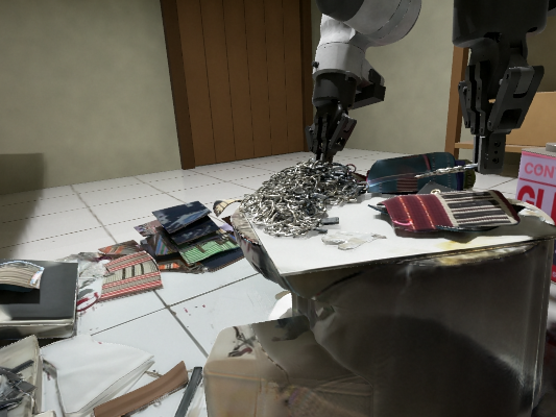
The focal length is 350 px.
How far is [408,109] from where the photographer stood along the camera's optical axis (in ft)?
7.114

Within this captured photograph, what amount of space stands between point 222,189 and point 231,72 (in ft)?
3.122

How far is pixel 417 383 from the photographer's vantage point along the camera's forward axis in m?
0.328

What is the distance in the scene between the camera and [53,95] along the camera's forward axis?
1.684m

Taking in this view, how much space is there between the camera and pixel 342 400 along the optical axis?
1.130ft

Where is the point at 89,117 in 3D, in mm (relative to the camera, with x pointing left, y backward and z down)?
(970, -1786, -468)

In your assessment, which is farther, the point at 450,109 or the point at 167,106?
the point at 167,106

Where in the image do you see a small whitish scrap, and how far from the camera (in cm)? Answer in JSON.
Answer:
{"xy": [349, 243], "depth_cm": 32.7}

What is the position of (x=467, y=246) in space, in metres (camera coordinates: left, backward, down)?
(-0.169, -0.311, 0.034)

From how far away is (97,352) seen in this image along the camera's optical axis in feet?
1.609

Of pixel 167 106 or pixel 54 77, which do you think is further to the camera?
pixel 167 106

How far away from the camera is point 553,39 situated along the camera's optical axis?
1513 mm

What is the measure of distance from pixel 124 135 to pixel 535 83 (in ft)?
6.382

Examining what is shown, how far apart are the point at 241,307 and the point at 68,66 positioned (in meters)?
1.675

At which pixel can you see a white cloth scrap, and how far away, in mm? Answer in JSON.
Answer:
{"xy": [81, 369], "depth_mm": 455}

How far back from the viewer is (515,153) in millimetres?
1722

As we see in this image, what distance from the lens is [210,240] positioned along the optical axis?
0.842 m

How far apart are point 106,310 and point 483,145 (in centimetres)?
64.4

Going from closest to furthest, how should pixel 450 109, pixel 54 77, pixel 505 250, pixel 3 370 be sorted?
pixel 505 250
pixel 3 370
pixel 450 109
pixel 54 77
